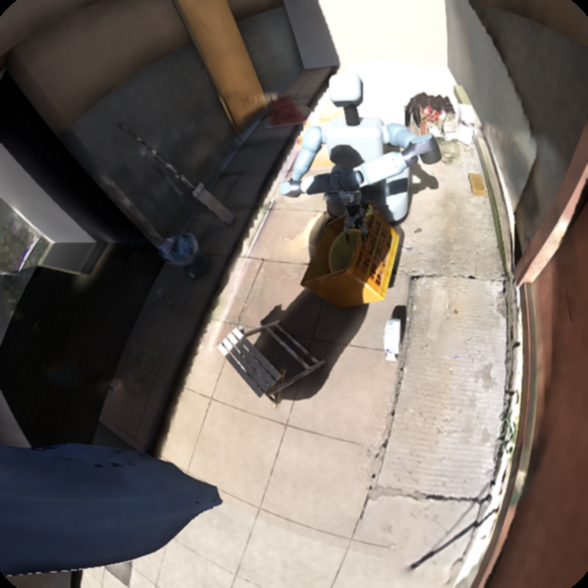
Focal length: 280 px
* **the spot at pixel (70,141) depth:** 4.1 ft
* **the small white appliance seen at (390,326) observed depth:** 4.1 ft
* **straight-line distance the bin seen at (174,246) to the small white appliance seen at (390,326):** 5.3 ft
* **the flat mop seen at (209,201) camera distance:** 6.8 ft
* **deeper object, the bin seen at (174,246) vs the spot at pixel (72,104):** the bin seen at (174,246)
